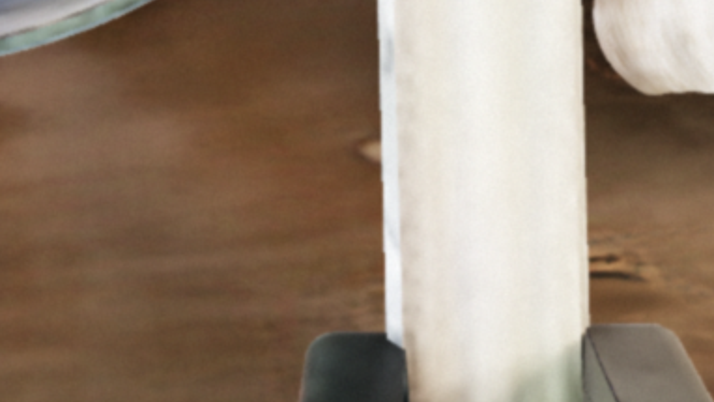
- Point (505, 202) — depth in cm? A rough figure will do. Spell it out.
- seven centimetres
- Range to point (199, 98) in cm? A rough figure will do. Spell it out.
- twenty-two centimetres
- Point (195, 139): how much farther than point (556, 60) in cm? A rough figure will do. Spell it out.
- fifteen centimetres
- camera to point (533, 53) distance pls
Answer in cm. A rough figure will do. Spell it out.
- seven centimetres
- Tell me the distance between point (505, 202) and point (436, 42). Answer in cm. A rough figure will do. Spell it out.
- one centimetre
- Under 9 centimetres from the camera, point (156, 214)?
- no
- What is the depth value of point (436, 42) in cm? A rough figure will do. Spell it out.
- seven centimetres
